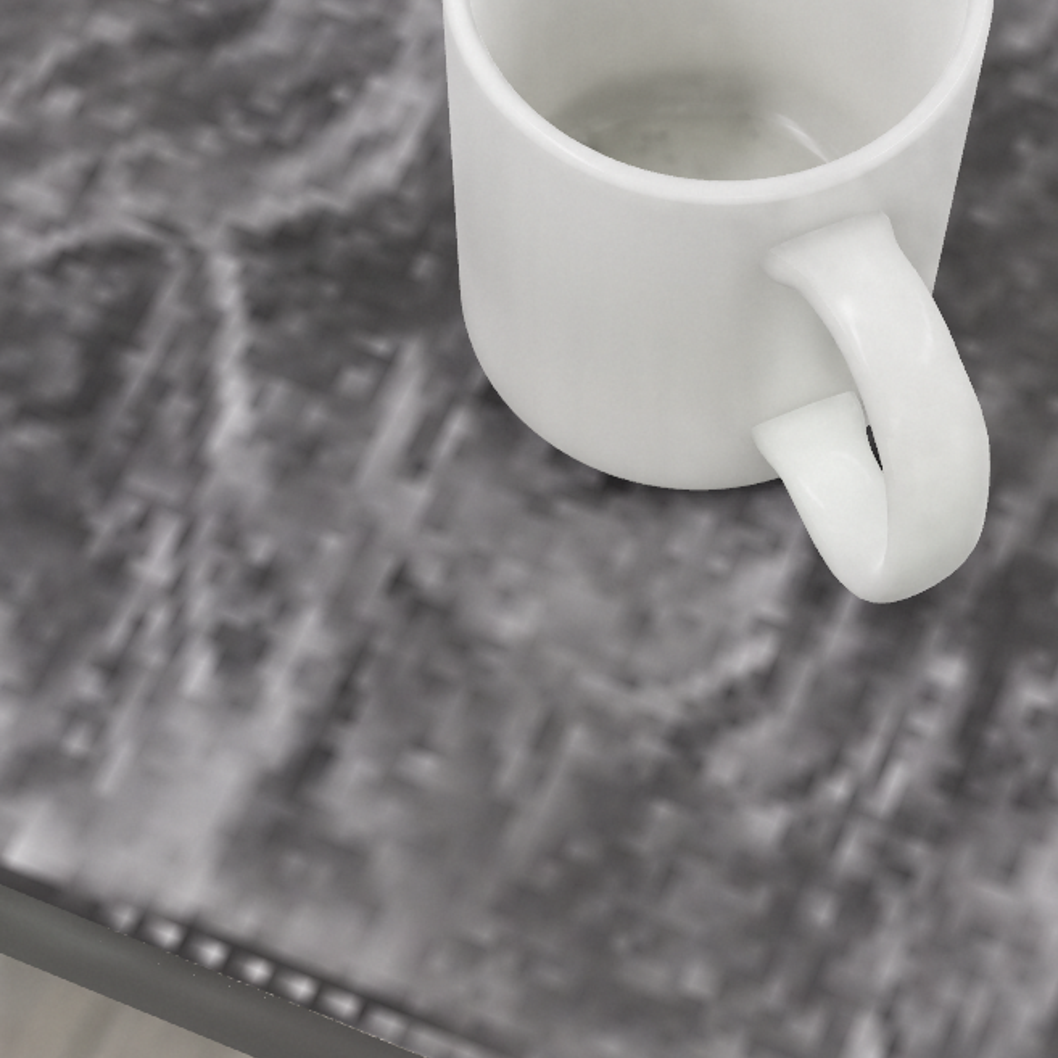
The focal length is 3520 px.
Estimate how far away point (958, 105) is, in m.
0.51
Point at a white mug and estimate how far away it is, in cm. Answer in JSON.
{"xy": [624, 57], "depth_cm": 59.8}
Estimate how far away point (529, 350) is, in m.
0.56
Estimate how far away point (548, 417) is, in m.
0.57
